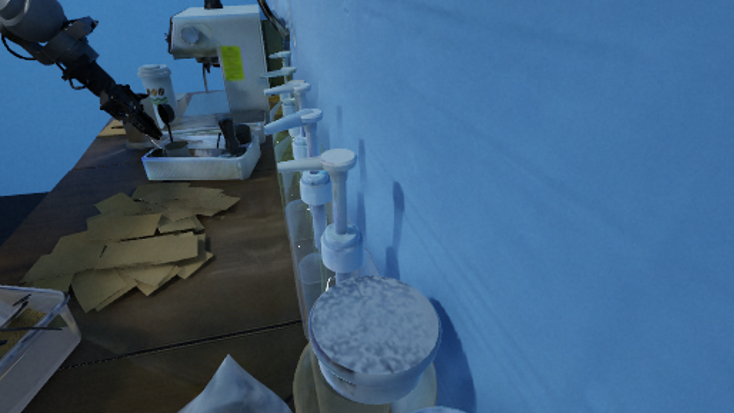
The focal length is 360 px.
(1) Let me know the depth of the brown cardboard sleeve at [184, 193].
Solution: The estimated depth of the brown cardboard sleeve at [184, 193] from the camera is 747 mm.
(2) From this vantage point, how far off is the card at [89, 290]?
Solution: From where the picture was taken, the card at [89, 290] is about 518 mm away.
(3) Would you say the black tamper at [226, 125] or point [357, 299] is farther from the camera?
Solution: Between the black tamper at [226, 125] and point [357, 299], the greater distance from the camera belongs to the black tamper at [226, 125].
(4) Of point [124, 192] and point [216, 2], which is a longer way from the camera?
Solution: In this photo, of point [124, 192] and point [216, 2], the more distant one is point [216, 2].
(5) If you measured from the camera, would point [227, 27] or point [349, 305] be closer?
Solution: Between point [349, 305] and point [227, 27], the nearer to the camera turns out to be point [349, 305].
(6) Is point [357, 369] set back farther from the camera than point [164, 82]? Reply YES or NO.
Solution: NO
